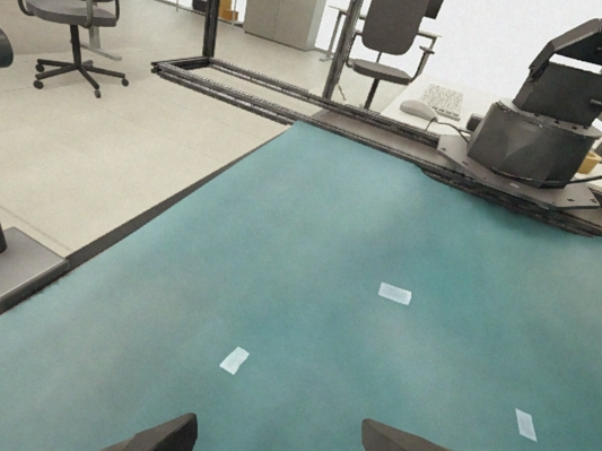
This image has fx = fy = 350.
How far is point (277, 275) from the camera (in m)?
0.282
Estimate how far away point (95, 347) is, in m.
0.202
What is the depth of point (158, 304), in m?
0.235
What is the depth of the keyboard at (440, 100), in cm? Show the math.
Physical span: about 11.9 cm
Opposite edges: (421, 94), (461, 107)
Apparent span = sqrt((461 - 421)^2 + (107 - 94)^2) = 42 px
Depth = focal length * physical span / apparent span = 350 * 11.9 / 42 = 99.2 cm
